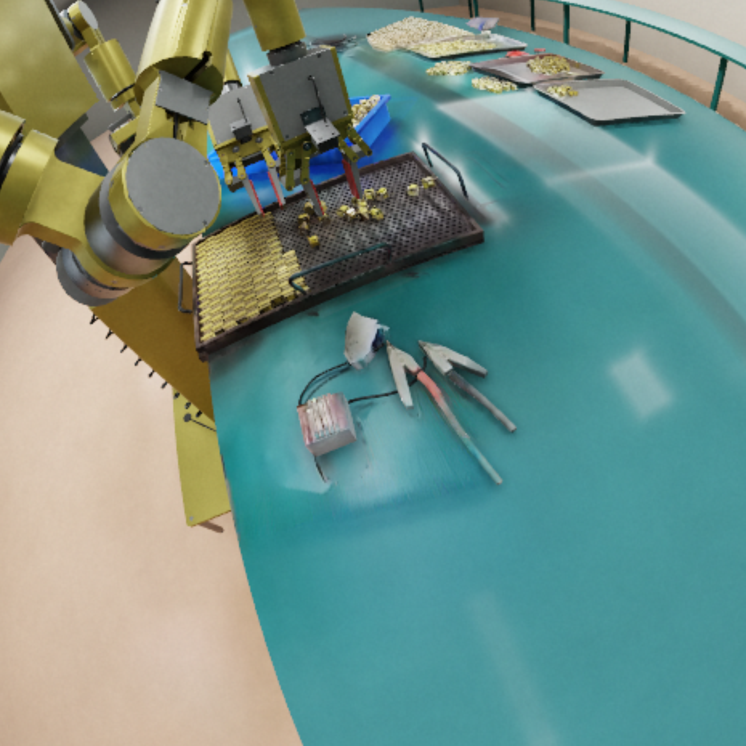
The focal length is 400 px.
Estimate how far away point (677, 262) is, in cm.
43.4
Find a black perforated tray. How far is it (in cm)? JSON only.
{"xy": [345, 251], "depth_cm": 51.9}
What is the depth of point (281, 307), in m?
0.47
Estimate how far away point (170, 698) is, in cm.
92.0
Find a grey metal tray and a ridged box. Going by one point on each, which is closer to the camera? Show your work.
Grey metal tray: at (604, 97), depth: about 71.1 cm
Ridged box: at (323, 432), depth: about 36.6 cm
Depths: 36.6 < 71.1
Answer: ridged box
